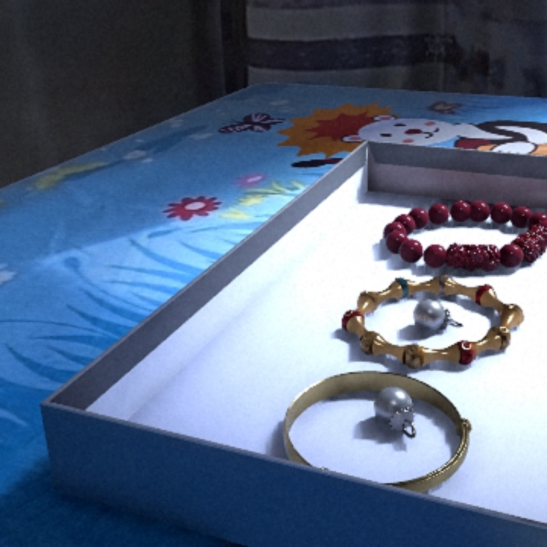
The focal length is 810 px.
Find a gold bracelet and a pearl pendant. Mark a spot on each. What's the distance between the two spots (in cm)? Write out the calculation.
Gold bracelet: at (371, 304), depth ≈ 35.4 cm
Pearl pendant: at (429, 315), depth ≈ 33.4 cm
Gap in the image plane ≈ 2.2 cm
Depth gap = 35.4 − 33.4 = 2.0 cm
Total distance = √(gap in the image plane² + depth gap²) = √(2.2² + 2.0²) = 3.0 cm
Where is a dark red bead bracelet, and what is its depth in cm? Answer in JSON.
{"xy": [417, 219], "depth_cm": 43.7}
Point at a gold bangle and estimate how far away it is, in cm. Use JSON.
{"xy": [371, 382], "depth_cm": 29.9}
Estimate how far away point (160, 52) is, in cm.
107.1
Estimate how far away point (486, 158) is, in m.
0.47
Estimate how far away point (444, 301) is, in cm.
36.5
